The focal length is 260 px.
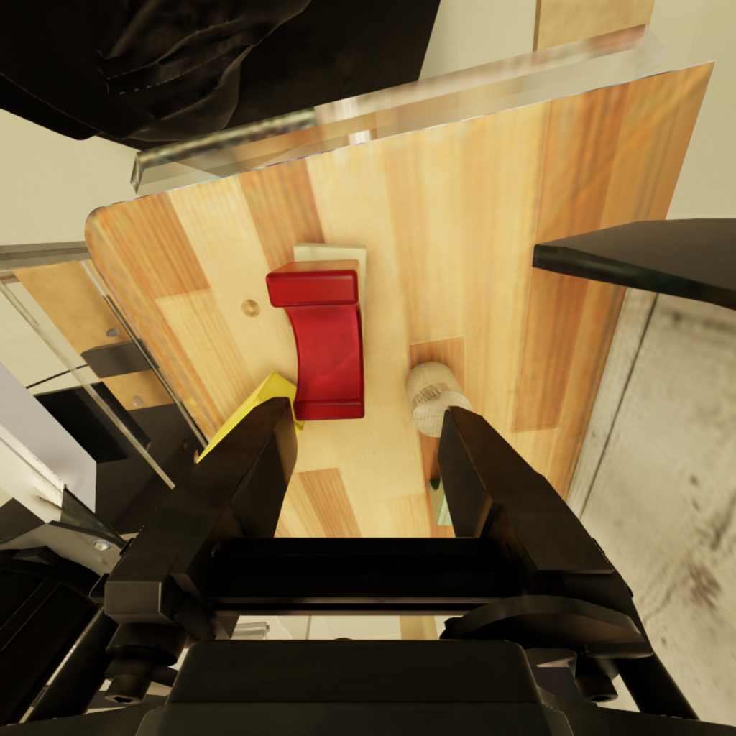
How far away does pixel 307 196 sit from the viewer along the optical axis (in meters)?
0.108

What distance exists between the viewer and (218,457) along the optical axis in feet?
0.207

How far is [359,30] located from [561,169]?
33.7 cm

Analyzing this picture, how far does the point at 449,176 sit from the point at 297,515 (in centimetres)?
24.3

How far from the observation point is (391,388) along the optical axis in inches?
6.06

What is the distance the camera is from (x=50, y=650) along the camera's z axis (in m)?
0.174

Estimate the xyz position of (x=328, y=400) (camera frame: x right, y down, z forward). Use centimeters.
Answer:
(-1.6, 1.3, 10.6)

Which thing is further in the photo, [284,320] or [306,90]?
[306,90]

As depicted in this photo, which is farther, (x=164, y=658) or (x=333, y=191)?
(x=333, y=191)

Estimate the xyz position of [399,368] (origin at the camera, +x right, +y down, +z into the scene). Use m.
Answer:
(0.018, 0.000, 0.147)

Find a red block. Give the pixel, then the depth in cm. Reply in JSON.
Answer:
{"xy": [333, 307], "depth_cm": 9.7}

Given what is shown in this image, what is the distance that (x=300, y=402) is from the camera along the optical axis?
0.106 m

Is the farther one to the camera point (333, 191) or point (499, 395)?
point (499, 395)

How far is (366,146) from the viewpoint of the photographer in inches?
3.96

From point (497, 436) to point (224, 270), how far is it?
0.131 m

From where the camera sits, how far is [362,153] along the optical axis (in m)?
0.101

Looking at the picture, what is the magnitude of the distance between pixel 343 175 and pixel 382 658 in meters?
0.131

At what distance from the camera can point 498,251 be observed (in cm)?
11.8
